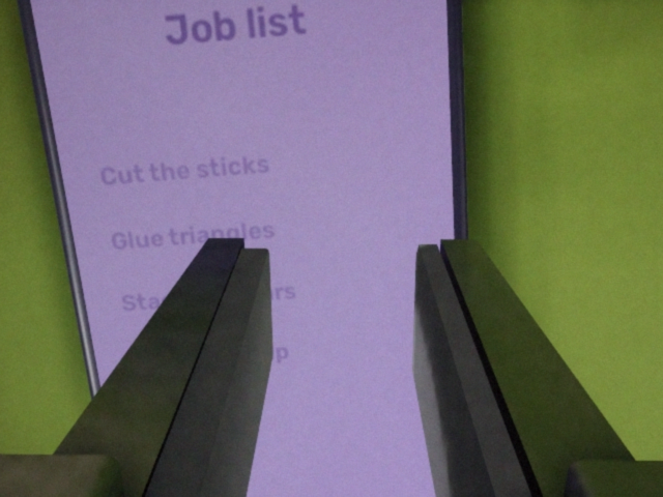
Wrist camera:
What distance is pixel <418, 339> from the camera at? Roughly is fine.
7 cm
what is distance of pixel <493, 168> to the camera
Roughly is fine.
12 cm
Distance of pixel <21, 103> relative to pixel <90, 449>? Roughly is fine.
10 cm
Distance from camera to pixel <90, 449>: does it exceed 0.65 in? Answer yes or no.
Yes
